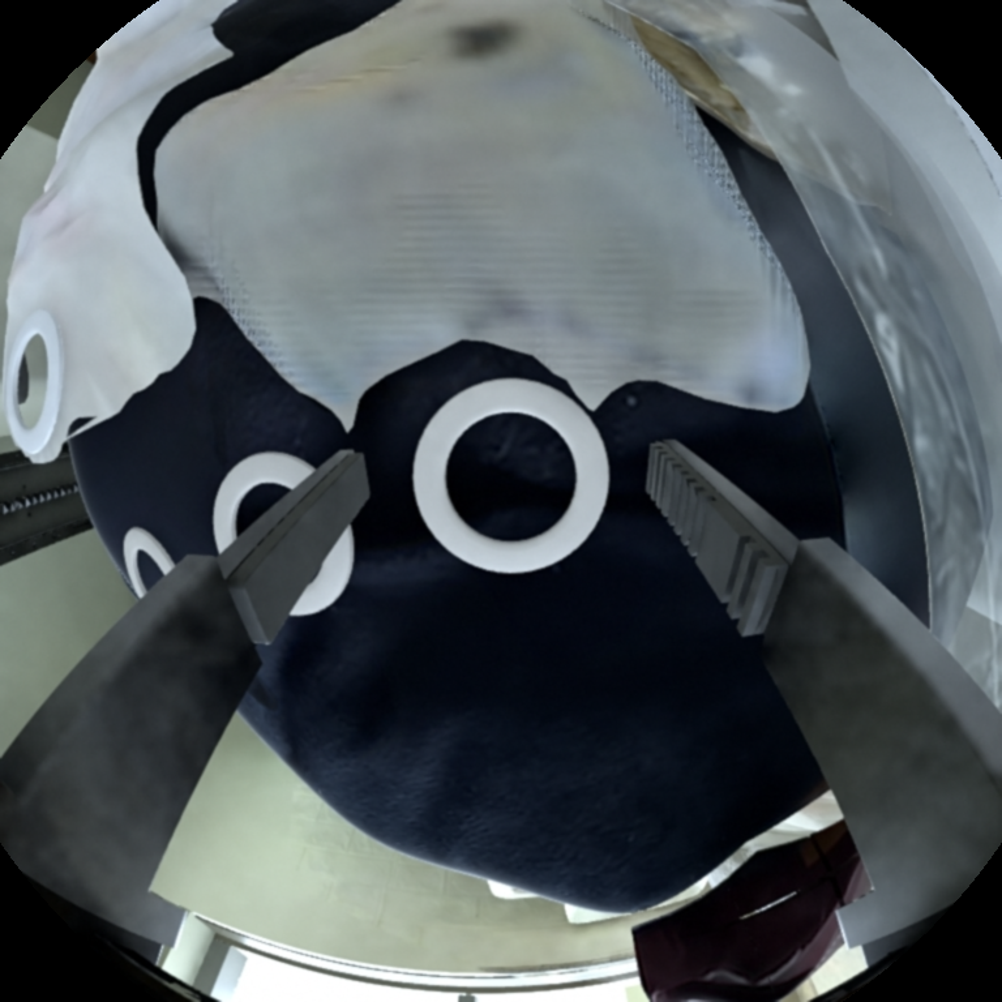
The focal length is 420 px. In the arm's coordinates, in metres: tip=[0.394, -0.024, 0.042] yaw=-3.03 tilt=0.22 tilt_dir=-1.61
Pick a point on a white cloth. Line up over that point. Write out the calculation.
White cloth: pixel (123, 277)
Spot straight below the gripper: (505, 457)
Error right in the picture: about -0.117 m
Error up in the picture: about 0.069 m
Picture right, in the arm's axes = (cos(yaw), sin(yaw)) = (cos(-3.03), sin(-3.03)) = (-0.994, -0.111)
Picture up, in the arm's axes = (-sin(yaw), cos(yaw)) = (0.111, -0.994)
Move = error right * picture right + error up * picture up = -0.117 * (-0.994, -0.111) + 0.069 * (0.111, -0.994) = (0.124, -0.056) m
Target = tip + move = (0.394, -0.024) + (0.124, -0.056) = (0.518, -0.080) m
Distance to move = sqrt(0.124^2 + (-0.056)^2) = 0.136 m
Lined up to begin with (within 0.02 m)? 0.136 >= 0.02, so no
